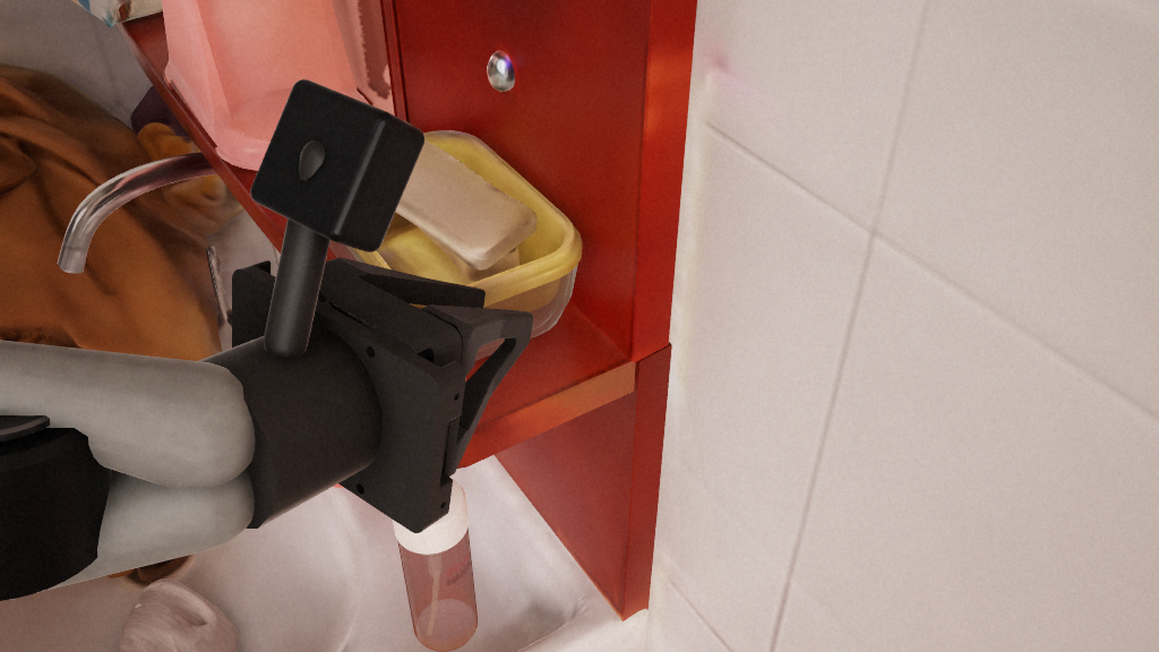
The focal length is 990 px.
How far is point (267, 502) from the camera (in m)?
0.309
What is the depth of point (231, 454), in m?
0.295
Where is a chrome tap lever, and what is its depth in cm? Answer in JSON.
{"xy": [216, 277], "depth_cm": 83.7}
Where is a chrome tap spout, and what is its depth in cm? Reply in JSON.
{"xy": [75, 239], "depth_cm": 68.3}
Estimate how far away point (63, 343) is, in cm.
82.3
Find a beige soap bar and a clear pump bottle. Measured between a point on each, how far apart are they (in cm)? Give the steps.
Beige soap bar: pixel (439, 183), depth: about 49.3 cm
Clear pump bottle: pixel (451, 620), depth: about 63.8 cm
Difference across the image: about 26.0 cm
Depth difference = 63.8 - 49.3 = 14.5 cm
Total distance = sqrt(difference across the image^2 + depth difference^2) = sqrt(26.0^2 + 14.5^2) = 29.8 cm
